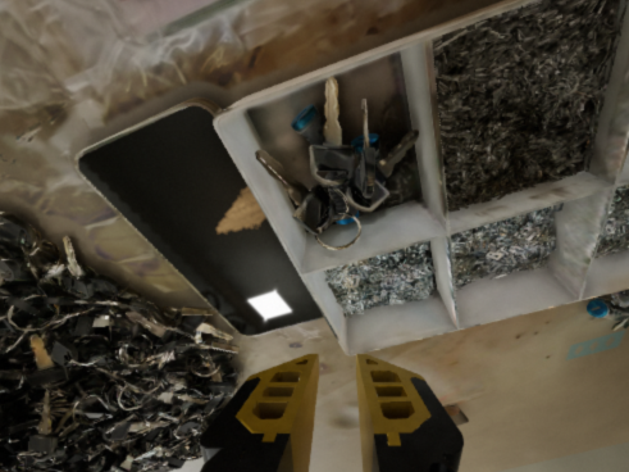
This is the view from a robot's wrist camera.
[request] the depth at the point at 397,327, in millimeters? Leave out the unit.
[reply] 206
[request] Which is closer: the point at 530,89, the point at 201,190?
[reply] point at 530,89
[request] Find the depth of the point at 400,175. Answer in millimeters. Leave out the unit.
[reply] 165
